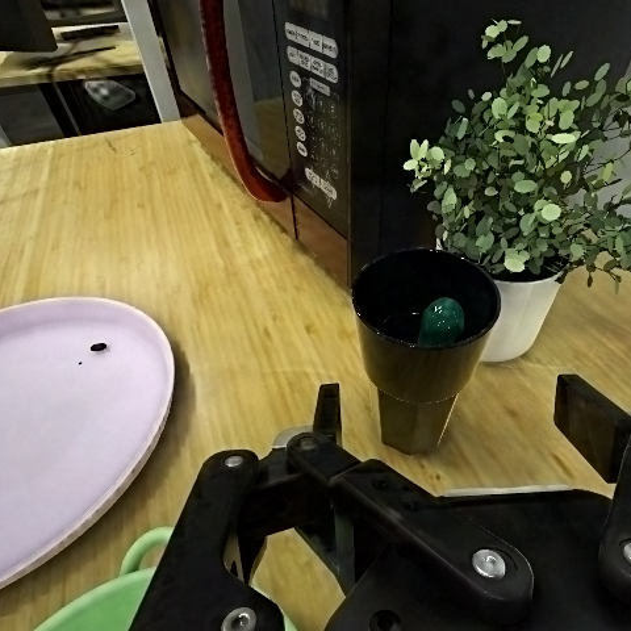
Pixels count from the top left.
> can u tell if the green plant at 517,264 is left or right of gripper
Right, that's it.
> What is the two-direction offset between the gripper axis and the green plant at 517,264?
To center the green plant at 517,264 on the tool axis, the gripper moves 5.3 cm to the right and 4.1 cm up.
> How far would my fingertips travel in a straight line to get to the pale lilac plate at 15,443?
About 31.6 cm from the pale lilac plate at 15,443.
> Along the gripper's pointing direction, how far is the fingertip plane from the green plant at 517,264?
I'd say 6.5 cm.
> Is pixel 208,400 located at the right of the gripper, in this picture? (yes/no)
No
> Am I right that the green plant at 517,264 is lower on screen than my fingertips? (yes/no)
No.
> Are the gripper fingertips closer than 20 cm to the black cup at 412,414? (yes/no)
Yes
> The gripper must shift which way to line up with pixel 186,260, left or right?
Left, as far as I can tell.
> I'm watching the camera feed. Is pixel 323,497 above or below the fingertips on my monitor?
In the frame, pixel 323,497 is below the fingertips.
